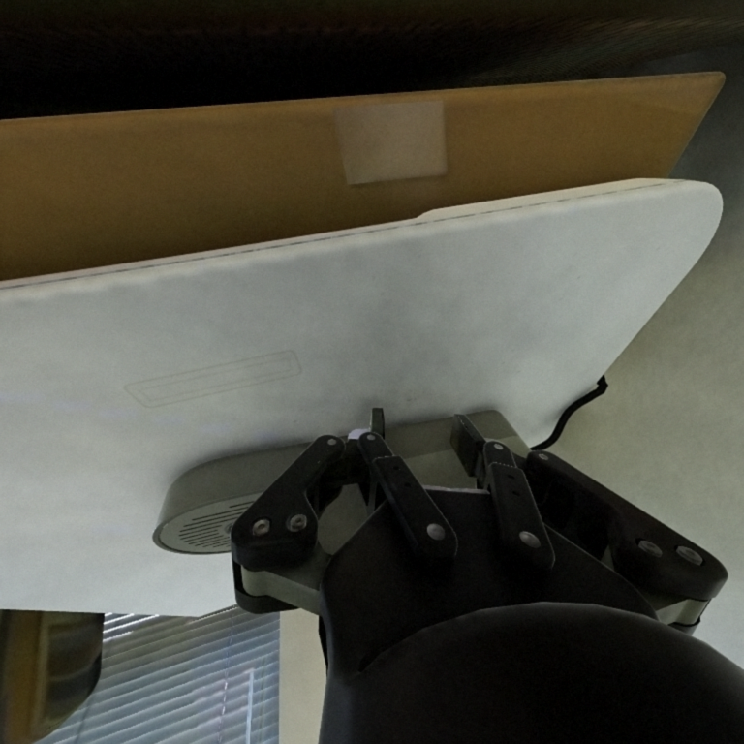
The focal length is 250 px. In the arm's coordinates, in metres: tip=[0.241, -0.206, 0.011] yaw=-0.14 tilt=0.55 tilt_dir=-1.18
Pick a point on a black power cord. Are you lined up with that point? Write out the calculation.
Black power cord: pixel (559, 429)
Spot straight below the gripper: (407, 403)
Offset right in the picture ≈ 0.175 m
Offset up in the picture ≈ -0.068 m
Picture right, in the arm's axes = (cos(yaw), sin(yaw)) = (cos(-0.14), sin(-0.14)) = (0.990, -0.140)
Picture up, in the arm's axes = (-sin(yaw), cos(yaw)) = (0.140, 0.990)
Move = offset right × picture right + offset up × picture up = 0.175 × (0.990, -0.140) + (-0.068) × (0.140, 0.990) = (0.164, -0.092) m
New position = tip + move = (0.241, -0.206) + (0.164, -0.092) = (0.405, -0.298) m
Distance to move = √(0.164² + (-0.092)²) = 0.188 m
Lined up (within 0.02 m)? 0.188 ≥ 0.02, so no
